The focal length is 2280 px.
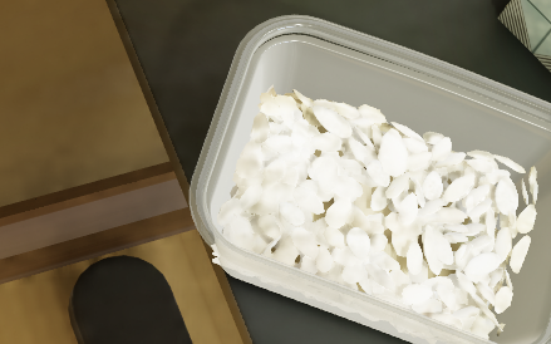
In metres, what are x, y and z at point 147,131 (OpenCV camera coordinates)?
(-0.097, -0.031, 1.728)

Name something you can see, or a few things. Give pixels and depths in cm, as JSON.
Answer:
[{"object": "pumpkin seed", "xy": [325, 117], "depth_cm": 113.6}]

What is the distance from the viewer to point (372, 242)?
3.674 ft

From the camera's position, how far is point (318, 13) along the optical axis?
3.941 feet

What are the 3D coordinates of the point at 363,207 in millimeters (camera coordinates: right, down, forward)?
(44, 18, 1136)

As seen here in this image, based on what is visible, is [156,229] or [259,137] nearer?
[259,137]

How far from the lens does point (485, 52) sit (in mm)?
1218

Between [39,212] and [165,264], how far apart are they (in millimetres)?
156

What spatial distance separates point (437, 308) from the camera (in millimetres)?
1120

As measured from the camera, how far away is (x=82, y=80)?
1585 mm

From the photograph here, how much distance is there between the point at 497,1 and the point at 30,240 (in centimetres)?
68.1

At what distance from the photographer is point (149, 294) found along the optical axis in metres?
1.84

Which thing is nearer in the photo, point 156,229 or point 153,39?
point 153,39

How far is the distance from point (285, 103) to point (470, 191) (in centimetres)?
10.3

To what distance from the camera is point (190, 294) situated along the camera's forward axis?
74.19 inches

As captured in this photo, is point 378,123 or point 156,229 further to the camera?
point 156,229

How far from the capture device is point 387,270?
112.1cm

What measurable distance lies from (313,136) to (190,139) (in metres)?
0.07
